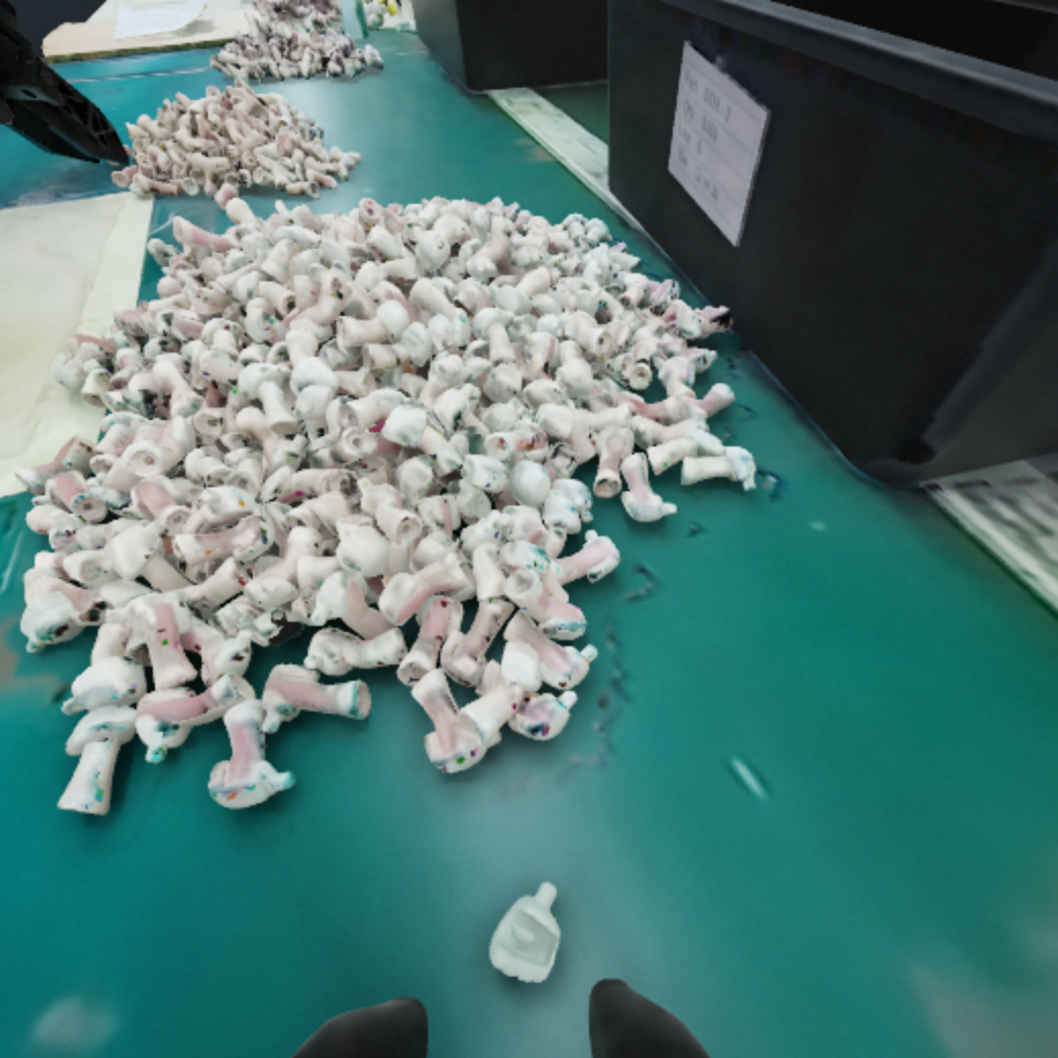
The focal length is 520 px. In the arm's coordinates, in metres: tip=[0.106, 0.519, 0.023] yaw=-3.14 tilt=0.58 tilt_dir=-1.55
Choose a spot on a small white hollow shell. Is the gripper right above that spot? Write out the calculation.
Small white hollow shell: at (531, 942)
Spot straight below the gripper: (519, 985)
Offset right in the picture ≈ 0.002 m
Offset up in the picture ≈ 0.006 m
Picture right, in the arm's axes = (cos(yaw), sin(yaw)) = (cos(-3.14), sin(-3.14)) = (-1.000, -0.002)
Picture up, in the arm's axes = (-sin(yaw), cos(yaw)) = (0.002, -1.000)
Move = offset right × picture right + offset up × picture up = 0.002 × (-1.000, -0.002) + 0.006 × (0.002, -1.000) = (-0.002, -0.006) m
Goal = tip + move = (0.106, 0.519) + (-0.002, -0.006) = (0.104, 0.513) m
Length of the move = √((-0.002)² + (-0.006)²) = 0.006 m
Lined up (within 0.02 m)? 0.006 < 0.02, so yes
